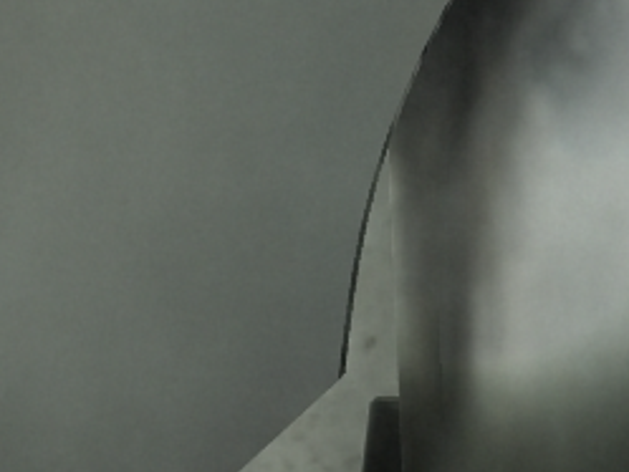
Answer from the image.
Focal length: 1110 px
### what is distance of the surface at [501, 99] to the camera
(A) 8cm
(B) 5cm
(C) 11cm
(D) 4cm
(C)

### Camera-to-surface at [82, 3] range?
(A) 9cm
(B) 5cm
(A)

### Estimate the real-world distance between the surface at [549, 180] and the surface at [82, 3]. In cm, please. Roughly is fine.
5cm.

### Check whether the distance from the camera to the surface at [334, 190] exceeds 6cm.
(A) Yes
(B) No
(A)

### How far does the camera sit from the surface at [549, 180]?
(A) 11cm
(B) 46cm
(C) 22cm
(A)

